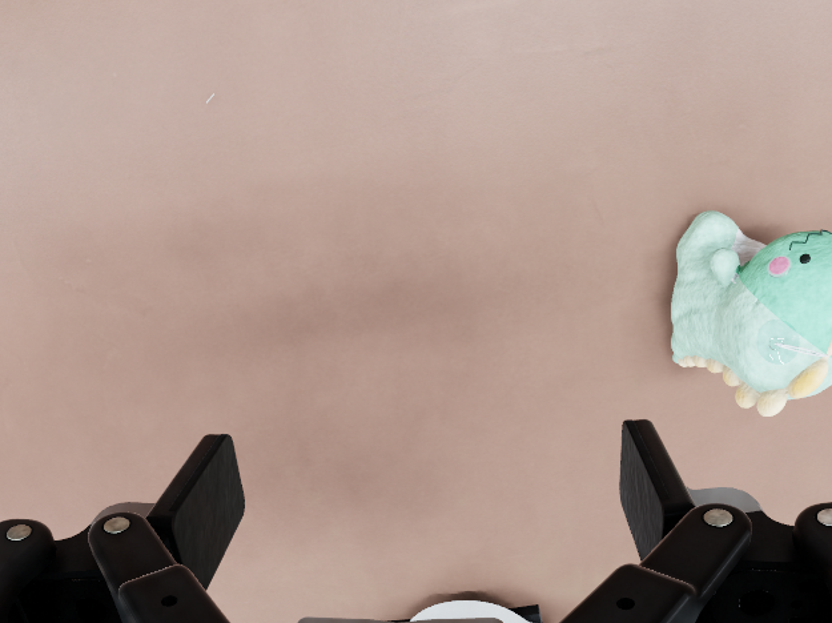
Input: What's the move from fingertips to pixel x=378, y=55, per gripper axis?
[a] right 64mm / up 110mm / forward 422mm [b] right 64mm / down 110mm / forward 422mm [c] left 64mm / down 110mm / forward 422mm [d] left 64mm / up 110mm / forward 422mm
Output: [d]
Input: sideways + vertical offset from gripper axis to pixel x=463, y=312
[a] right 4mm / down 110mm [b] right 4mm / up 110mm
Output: [a]
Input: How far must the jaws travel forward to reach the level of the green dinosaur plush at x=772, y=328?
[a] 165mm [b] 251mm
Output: [b]
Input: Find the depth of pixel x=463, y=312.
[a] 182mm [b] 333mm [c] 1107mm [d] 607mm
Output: [d]
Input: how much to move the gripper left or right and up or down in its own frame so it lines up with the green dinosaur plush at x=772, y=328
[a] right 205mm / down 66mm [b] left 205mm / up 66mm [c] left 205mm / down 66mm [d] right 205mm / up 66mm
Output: [a]
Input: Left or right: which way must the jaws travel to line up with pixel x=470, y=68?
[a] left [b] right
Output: [b]
